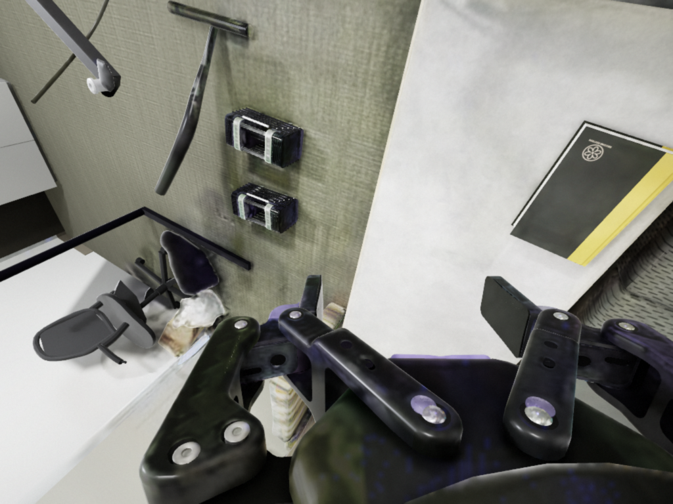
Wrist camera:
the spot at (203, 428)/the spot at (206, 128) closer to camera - the spot at (203, 428)
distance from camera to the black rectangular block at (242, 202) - 1593 mm
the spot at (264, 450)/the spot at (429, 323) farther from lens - the spot at (429, 323)
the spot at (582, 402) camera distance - 79 mm
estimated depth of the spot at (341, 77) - 1194 mm
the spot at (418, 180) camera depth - 787 mm
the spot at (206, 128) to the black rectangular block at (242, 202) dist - 473 mm
